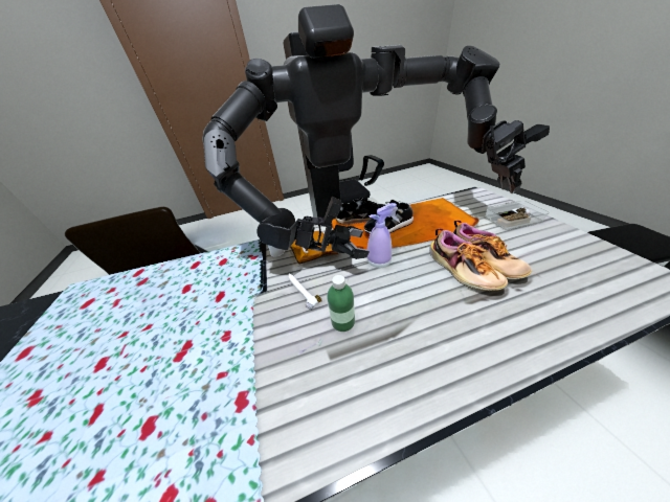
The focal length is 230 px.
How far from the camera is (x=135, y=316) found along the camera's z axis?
679 millimetres

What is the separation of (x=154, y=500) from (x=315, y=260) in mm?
623

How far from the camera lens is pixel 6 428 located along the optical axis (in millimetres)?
469

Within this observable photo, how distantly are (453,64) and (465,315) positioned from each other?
883 mm

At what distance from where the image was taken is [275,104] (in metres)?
0.81

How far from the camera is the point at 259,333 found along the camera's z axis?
0.60 metres

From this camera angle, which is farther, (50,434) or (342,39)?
(342,39)

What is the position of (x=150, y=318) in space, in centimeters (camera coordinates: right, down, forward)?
(-54.6, 20.0, 66.8)

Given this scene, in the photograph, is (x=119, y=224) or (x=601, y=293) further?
(x=119, y=224)

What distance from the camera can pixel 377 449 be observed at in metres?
0.39

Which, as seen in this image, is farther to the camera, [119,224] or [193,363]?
[119,224]

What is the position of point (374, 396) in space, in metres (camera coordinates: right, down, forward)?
(0.080, 0.296, 0.457)

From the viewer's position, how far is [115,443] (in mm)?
431

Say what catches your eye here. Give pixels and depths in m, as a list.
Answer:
- purple spray bottle (383,253): 0.719 m
- beige pink sneaker (467,259): 0.650 m
- clear plastic tub (493,217): 0.891 m
- black office chair (353,187): 2.133 m
- green bottle (339,316): 0.536 m

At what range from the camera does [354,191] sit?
2.06 meters

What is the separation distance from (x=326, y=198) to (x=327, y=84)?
546 mm

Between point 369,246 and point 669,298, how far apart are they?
766 millimetres

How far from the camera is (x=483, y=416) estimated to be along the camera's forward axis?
418mm
